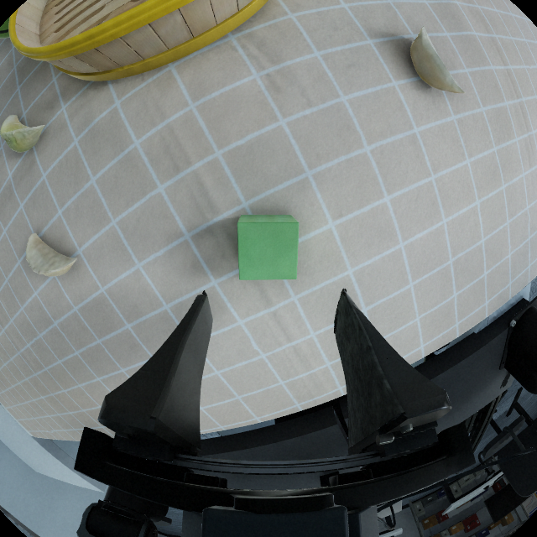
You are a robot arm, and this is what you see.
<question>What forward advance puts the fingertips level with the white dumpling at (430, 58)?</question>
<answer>3.8 inches</answer>
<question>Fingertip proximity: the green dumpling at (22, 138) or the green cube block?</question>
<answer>The green cube block</answer>
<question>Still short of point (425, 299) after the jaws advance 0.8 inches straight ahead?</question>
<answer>Yes</answer>
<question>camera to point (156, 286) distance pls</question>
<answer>7.2 inches</answer>
